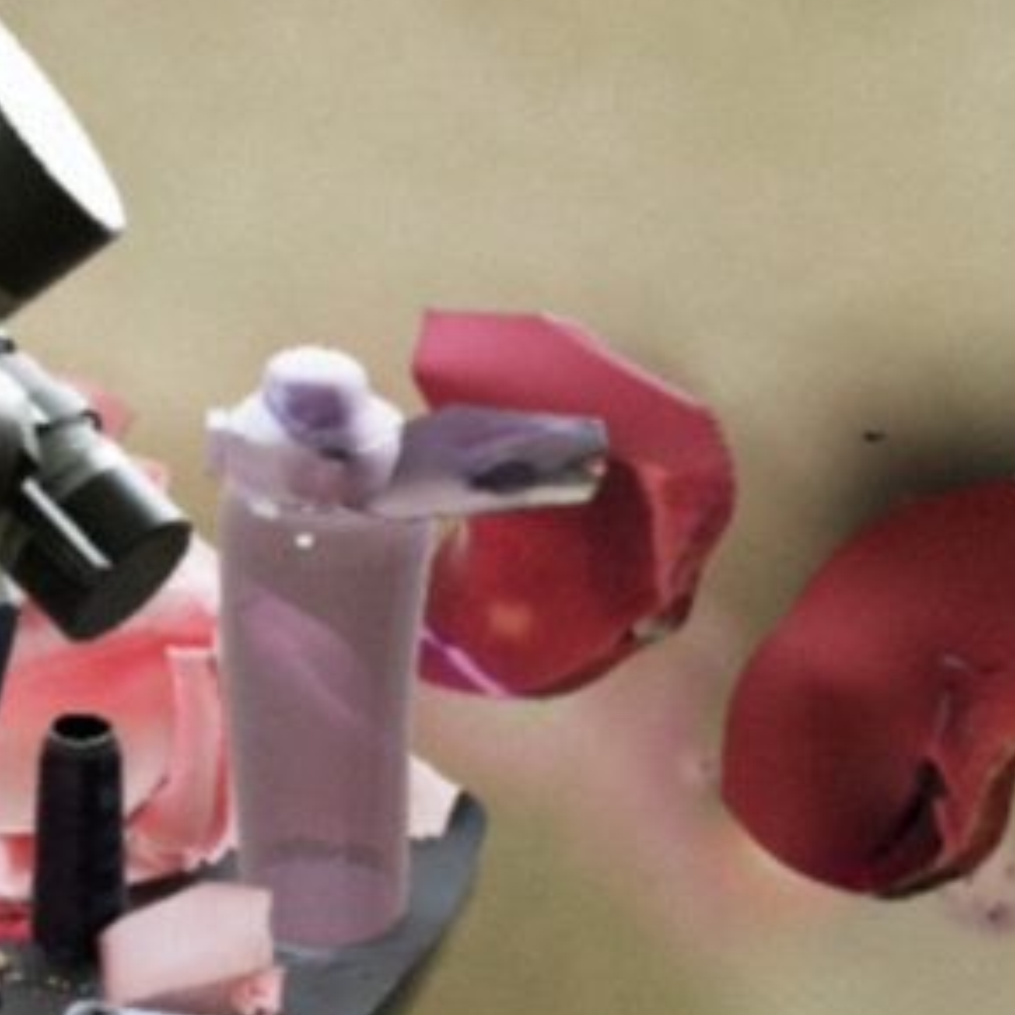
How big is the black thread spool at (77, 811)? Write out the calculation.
Real size ~ 13.5 cm
Opposite edges: (77, 711), (77, 969)
Size in pixels = 969 - 711 = 258 px
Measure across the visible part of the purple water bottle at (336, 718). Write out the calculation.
Real size ~ 9.9 cm
Opposite edges: (220, 709), (412, 725)
Size in pixels = sqrt((412 - 220)**2 + (725 - 709)**2) = 193 px
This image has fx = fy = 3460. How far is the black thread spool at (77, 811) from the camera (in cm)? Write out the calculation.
Depth = focal length * real size / size in pixels = 3460 * 13.5 / 258 = 181.0 cm
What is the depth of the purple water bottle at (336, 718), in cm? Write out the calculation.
Depth = focal length * real size / size in pixels = 3460 * 9.9 / 193 = 177.5 cm
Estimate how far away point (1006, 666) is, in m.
1.781
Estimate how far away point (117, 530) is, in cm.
136.7
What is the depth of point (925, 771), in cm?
179.8
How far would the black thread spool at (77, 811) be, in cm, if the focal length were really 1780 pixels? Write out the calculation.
Depth = focal length * real size / size in pixels = 1780 * 13.5 / 258 = 93.1 cm
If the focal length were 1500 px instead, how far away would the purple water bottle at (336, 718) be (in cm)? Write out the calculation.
Depth = focal length * real size / size in pixels = 1500 * 9.9 / 193 = 76.9 cm
